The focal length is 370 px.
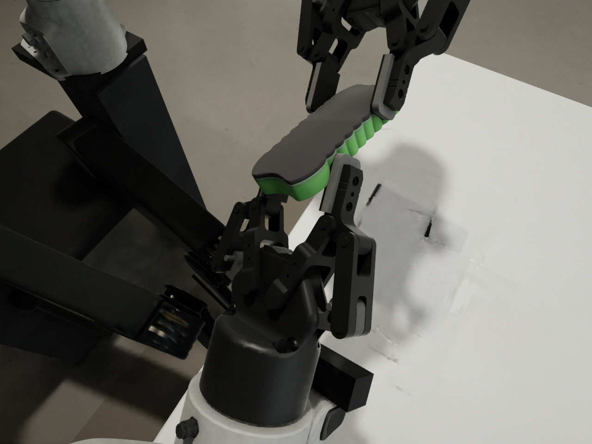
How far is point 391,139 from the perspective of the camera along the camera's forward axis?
627mm

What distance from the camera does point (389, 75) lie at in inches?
9.37

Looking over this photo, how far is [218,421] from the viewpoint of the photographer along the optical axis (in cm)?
21.5

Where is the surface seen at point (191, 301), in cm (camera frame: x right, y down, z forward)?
(-20.3, 15.4, 71.1)

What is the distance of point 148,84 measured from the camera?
0.836m

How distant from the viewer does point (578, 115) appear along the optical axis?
0.661 m

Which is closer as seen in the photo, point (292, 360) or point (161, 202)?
point (292, 360)

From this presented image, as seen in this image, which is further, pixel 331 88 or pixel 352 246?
pixel 331 88

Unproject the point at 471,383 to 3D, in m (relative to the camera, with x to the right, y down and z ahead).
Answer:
(0.214, 0.198, 0.449)

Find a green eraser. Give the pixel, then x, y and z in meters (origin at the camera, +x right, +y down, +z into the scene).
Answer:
(332, 123), at (0.025, -0.066, 0.246)

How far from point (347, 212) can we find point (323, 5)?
0.594 ft

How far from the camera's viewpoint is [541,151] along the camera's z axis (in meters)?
0.622

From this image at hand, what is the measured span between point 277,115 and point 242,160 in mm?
288

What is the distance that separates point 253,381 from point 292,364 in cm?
2.5

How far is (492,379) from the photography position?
0.452m

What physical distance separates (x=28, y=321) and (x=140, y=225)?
0.549m

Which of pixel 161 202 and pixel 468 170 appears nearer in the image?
pixel 468 170

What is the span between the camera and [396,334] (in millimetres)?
475
